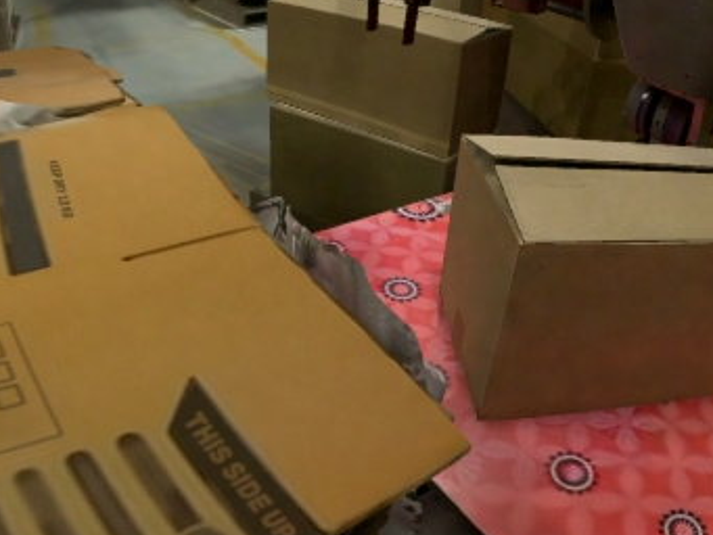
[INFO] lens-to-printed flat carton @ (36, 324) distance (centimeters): 50.7
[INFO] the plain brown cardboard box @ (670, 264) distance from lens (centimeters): 62.7
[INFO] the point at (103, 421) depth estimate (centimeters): 45.3
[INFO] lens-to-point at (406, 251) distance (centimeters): 104.2
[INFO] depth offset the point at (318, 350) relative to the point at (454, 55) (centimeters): -66.4
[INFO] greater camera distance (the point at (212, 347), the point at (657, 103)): point at (657, 103)
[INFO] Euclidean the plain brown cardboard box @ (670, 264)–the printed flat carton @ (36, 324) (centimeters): 62.5
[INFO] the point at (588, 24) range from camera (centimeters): 104.3
